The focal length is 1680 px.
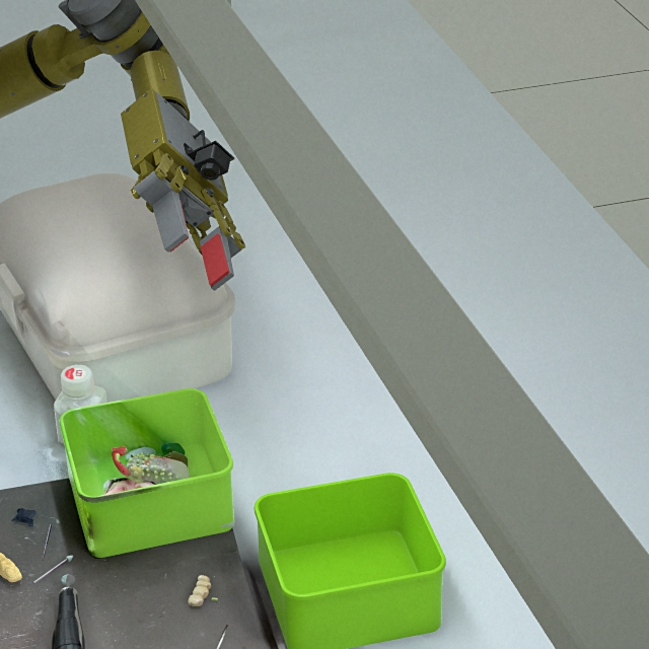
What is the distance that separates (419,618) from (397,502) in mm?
127

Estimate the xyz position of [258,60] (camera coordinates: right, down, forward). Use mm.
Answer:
(-44, -174, 1107)

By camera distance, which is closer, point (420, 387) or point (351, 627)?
point (420, 387)

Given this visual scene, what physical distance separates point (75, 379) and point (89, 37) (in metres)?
0.369

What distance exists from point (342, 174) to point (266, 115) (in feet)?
0.297

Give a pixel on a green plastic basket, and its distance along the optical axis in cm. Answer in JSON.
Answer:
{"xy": [174, 517], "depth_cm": 145.7}

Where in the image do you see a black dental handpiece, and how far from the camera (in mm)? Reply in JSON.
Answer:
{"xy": [71, 629], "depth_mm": 1351}

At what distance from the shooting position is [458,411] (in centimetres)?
78.5

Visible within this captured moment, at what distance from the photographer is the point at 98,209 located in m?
1.708

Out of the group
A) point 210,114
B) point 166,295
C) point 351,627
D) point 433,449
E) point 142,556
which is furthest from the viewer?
point 166,295

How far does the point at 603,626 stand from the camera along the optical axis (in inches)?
26.24

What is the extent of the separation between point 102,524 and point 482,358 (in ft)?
2.263

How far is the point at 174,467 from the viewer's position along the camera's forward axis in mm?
1493

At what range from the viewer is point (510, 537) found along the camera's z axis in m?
0.712

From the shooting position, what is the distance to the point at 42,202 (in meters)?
1.721

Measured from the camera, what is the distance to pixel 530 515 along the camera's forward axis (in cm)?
72.3

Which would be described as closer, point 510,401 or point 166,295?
point 510,401

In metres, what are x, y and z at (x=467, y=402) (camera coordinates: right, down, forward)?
(0.068, 0.037, 0.791)

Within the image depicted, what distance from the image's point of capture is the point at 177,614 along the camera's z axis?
1.400m
